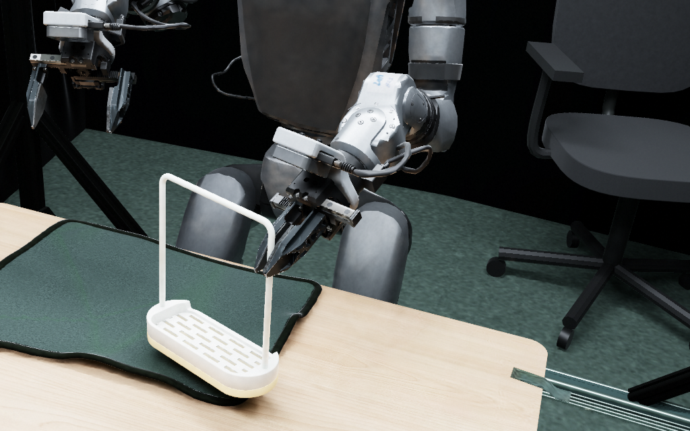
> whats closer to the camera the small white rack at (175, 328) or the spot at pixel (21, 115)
The small white rack at (175, 328).
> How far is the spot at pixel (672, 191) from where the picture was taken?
6.3 feet.
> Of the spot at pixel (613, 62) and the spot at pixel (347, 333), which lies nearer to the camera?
The spot at pixel (347, 333).
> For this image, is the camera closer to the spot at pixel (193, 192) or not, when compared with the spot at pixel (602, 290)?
Yep.
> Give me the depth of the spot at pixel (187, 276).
3.4 feet.
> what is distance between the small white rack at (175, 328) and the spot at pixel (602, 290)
5.9 feet.
